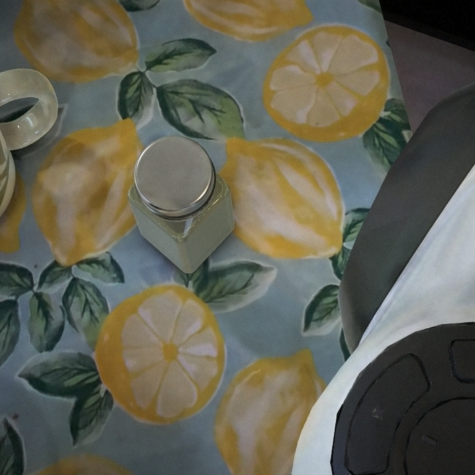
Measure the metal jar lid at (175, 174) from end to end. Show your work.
Real span ≈ 4.3 cm
Opposite edges: (175, 135), (175, 218)
Span in the image = 218 - 135 = 83 px
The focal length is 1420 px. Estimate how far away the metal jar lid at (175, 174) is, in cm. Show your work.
Distance = focal length · real span / span in the image = 1420 · 4.3 / 83 = 73.6 cm
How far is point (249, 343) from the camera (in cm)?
81.7
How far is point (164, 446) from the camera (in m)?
0.800
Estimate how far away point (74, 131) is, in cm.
85.6
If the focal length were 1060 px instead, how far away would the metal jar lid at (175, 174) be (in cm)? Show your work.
Distance = focal length · real span / span in the image = 1060 · 4.3 / 83 = 54.9 cm
